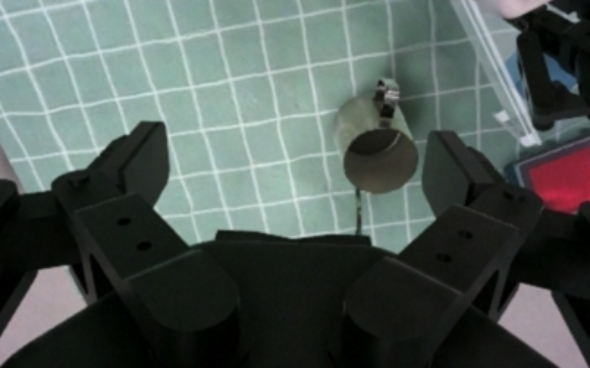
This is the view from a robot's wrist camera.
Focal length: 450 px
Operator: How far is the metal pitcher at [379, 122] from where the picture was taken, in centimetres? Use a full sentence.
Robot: The range from the camera to the metal pitcher at [379, 122] is 37.6 cm.
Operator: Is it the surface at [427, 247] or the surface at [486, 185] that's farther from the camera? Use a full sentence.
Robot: For the surface at [427, 247] versus the surface at [486, 185], the deeper object is the surface at [486, 185].
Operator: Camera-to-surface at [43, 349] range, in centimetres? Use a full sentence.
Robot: The distance from the camera to the surface at [43, 349] comes out to 6.6 cm.
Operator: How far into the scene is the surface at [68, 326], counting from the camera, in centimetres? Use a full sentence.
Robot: From where the picture was taken, the surface at [68, 326] is about 7.0 cm away.
